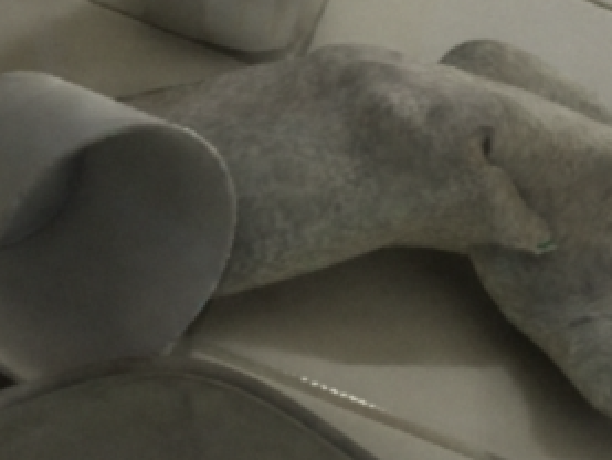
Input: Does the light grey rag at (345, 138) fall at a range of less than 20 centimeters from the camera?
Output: No
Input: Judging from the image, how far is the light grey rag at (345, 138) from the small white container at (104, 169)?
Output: Roughly 5.0 centimeters
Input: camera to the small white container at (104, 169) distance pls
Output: Roughly 36.3 centimeters
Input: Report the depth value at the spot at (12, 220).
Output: Roughly 36.3 centimeters
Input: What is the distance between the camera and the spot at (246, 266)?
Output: Roughly 36.5 centimeters
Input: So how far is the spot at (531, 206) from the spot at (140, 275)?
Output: Roughly 8.6 centimeters
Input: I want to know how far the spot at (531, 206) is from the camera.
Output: Roughly 38.5 centimeters
